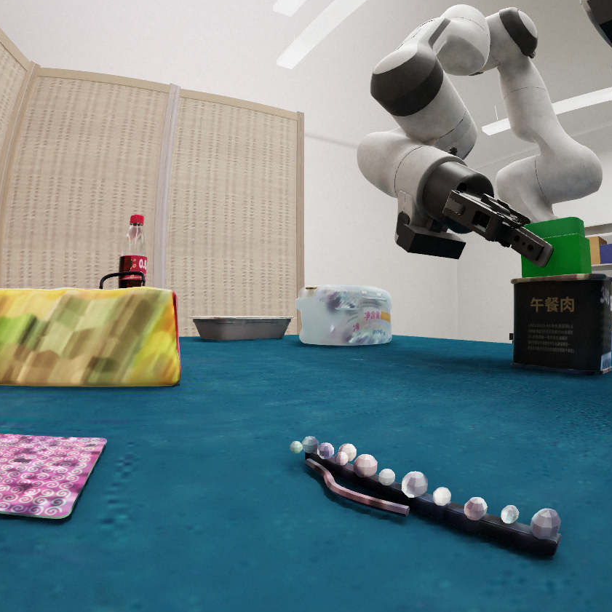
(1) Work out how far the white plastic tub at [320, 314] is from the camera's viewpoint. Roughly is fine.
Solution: 54 cm
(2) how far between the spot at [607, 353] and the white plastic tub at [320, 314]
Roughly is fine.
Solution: 40 cm
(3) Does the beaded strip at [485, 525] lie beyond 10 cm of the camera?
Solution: no
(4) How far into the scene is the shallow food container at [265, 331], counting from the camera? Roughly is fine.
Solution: 69 cm
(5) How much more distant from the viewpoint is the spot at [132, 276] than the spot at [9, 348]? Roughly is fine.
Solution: 44 cm
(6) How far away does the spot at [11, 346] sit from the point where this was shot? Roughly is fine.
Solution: 18 cm
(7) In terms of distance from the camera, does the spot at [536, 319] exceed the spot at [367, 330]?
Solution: no
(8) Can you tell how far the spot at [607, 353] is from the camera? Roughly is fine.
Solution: 22 cm
